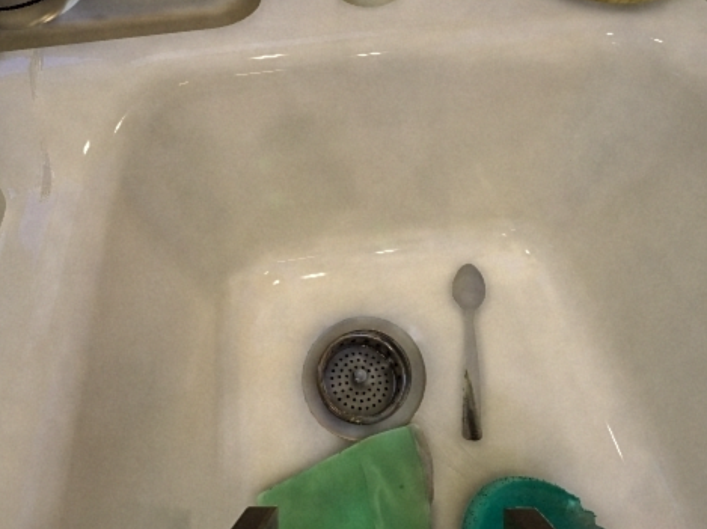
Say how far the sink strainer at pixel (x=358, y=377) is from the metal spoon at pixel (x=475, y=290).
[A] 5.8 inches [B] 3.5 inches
[A]
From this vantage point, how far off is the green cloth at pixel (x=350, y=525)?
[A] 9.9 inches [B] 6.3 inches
[A]
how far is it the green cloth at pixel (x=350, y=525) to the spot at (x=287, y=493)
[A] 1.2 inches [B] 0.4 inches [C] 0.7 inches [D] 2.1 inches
[D]
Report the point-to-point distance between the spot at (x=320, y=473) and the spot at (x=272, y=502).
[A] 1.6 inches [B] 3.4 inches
[A]
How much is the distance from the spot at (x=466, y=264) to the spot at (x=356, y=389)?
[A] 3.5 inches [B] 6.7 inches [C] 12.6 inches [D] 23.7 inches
[B]
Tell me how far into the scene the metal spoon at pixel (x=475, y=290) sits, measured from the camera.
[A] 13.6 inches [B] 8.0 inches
[A]
